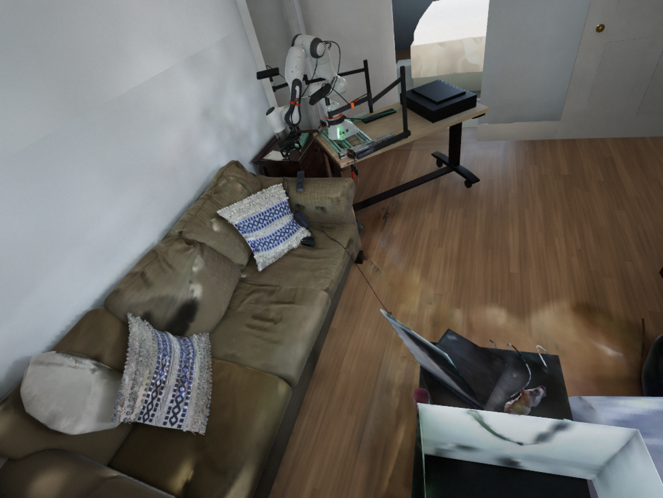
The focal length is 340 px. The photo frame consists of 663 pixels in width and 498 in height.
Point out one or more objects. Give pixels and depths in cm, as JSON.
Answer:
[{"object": "laptop", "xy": [465, 367], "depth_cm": 141.3}, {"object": "white open-topped container", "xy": [581, 439], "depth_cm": 89.3}, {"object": "black flat box", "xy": [441, 89], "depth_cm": 254.5}, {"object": "sofa back cushion", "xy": [177, 275], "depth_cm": 173.5}]

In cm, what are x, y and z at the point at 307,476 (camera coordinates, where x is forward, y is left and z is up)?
(164.6, 11.8, -110.8)

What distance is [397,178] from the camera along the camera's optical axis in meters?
3.322

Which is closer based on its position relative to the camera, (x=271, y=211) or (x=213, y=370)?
(x=213, y=370)

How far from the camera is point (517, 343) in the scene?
1906 millimetres

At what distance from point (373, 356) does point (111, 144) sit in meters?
1.814

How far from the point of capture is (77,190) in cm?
155.8

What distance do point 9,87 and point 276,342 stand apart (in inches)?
58.64

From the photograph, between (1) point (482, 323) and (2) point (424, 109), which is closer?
(1) point (482, 323)

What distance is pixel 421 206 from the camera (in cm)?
293.9

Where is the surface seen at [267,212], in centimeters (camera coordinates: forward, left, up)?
(209.8, 40.0, 22.7)

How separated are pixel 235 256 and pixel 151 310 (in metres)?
0.556

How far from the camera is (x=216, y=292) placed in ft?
6.021

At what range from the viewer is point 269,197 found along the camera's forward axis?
212.2cm

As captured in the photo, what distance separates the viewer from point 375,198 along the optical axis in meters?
2.963

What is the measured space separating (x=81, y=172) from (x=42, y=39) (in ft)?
1.755

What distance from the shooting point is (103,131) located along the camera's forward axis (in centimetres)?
164.1

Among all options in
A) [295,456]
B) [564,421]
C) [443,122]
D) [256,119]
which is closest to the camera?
[564,421]
